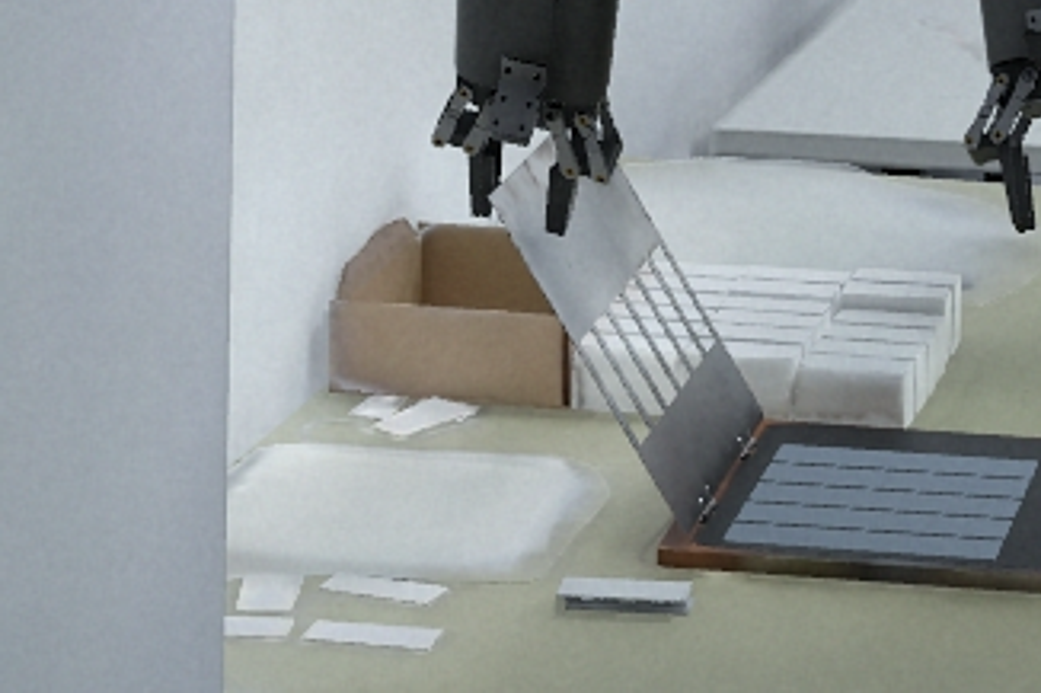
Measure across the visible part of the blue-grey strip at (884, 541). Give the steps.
Physical size ≈ 17.1 cm
Opposite edges: (728, 531), (999, 550)
Size in the image = √((999 − 728)² + (550 − 531)²) = 272 px
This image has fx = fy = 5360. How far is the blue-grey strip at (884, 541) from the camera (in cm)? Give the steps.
Distance = focal length × physical size / size in the image = 5360 × 17.1 / 272 = 337.0 cm
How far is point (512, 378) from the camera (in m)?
3.66
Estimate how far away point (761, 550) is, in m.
3.31
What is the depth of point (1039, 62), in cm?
358.9
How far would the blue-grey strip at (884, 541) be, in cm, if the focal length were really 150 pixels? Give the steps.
Distance = focal length × physical size / size in the image = 150 × 17.1 / 272 = 9.4 cm
